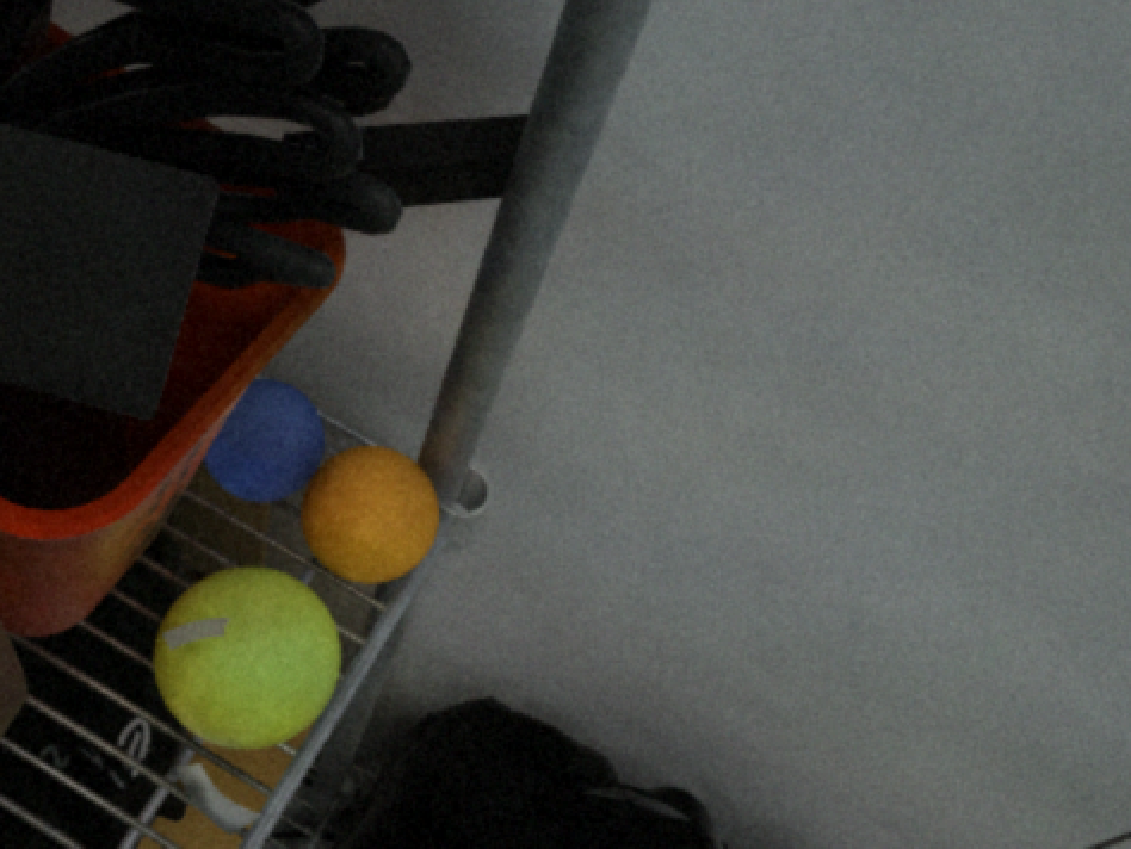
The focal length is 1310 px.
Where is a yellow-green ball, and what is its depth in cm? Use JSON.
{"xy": [223, 661], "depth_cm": 54.6}
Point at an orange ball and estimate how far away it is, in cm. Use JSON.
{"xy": [366, 509], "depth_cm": 59.5}
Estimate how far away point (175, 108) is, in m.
0.404
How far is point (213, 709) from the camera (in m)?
0.544
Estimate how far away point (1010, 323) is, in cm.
51.3
